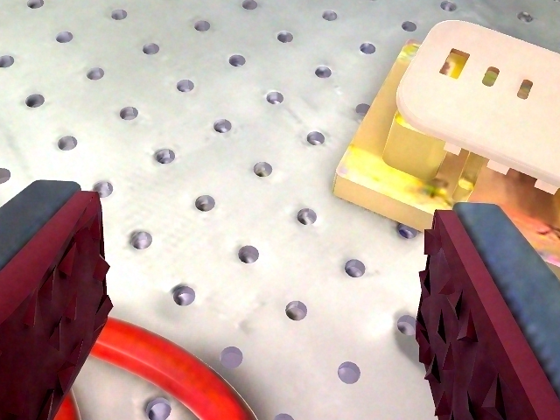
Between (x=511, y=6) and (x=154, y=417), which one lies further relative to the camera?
(x=511, y=6)

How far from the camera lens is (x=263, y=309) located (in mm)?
188

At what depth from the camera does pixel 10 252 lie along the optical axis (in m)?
0.055

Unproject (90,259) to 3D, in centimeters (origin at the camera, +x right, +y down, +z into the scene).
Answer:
(-2.0, 0.5, 6.8)

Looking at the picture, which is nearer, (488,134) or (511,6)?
(488,134)

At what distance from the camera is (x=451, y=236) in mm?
62

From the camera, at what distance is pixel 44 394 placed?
0.189 feet

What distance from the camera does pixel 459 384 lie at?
0.177ft

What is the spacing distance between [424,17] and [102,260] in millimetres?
230

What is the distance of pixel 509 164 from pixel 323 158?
6.6cm

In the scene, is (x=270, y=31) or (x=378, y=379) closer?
(x=378, y=379)

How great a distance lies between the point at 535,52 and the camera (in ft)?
0.658

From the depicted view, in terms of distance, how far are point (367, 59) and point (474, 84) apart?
0.229 ft

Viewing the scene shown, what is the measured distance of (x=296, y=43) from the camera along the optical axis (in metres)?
0.253

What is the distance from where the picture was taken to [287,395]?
0.572ft

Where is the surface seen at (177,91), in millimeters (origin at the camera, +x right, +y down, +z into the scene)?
(-38, -44, 235)

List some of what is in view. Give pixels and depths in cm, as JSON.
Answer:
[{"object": "peach cover", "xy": [542, 136], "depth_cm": 18.0}]

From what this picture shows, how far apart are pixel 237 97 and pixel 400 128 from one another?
7.2 cm
